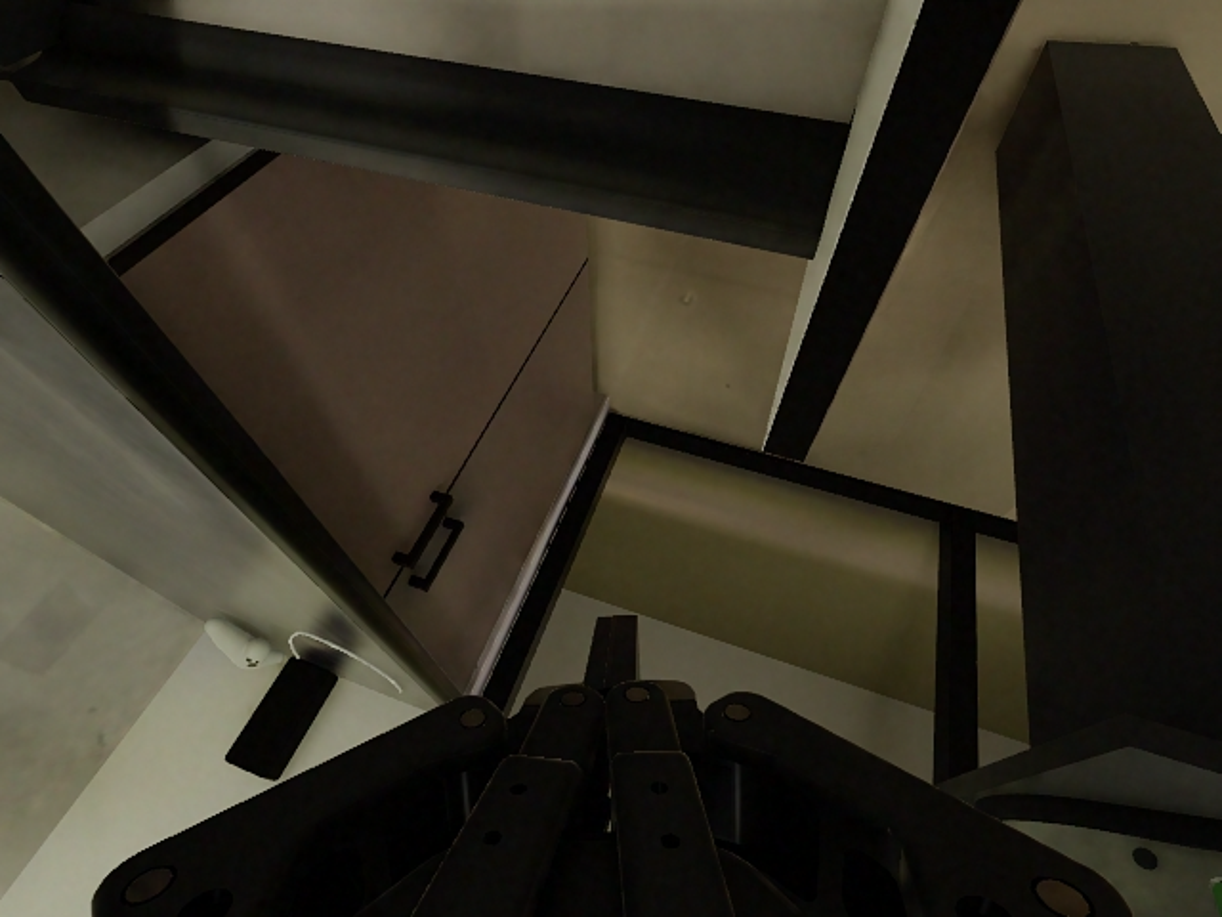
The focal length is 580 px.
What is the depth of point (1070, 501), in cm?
39.4
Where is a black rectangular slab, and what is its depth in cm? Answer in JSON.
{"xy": [294, 711], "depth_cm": 101.2}
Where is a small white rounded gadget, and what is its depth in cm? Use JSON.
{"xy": [249, 646], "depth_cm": 100.4}
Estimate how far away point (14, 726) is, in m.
0.86
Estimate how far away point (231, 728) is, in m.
1.05
